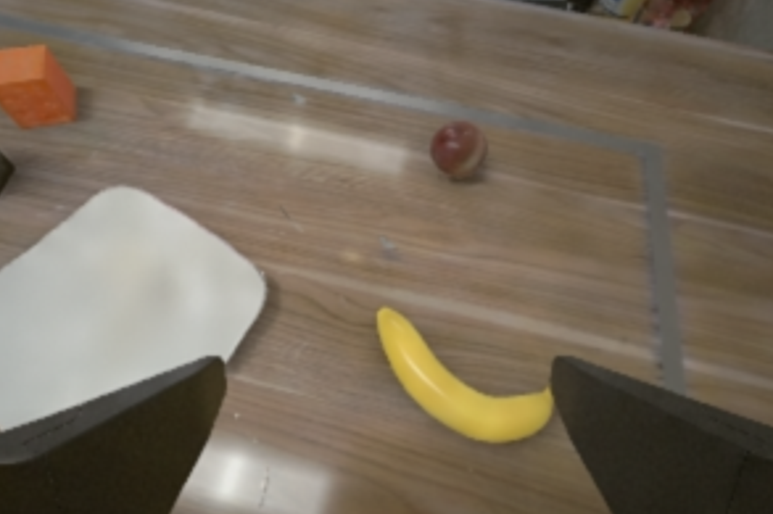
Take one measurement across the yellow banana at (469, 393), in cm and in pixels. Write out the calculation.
Real size ≈ 13.2 cm
Endpoints: (385, 351), (540, 428)
Size in pixels = √((540 − 385)² + (428 − 351)²) = 173 px
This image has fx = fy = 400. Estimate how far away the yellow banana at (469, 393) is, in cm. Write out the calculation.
Depth = focal length × real size / size in pixels = 400 × 13.2 / 173 = 30.5 cm
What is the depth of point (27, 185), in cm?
40.8
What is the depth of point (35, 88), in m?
0.406
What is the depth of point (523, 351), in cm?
36.1
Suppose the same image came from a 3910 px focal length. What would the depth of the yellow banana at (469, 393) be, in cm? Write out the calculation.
Depth = focal length × real size / size in pixels = 3910 × 13.2 / 173 = 298.3 cm
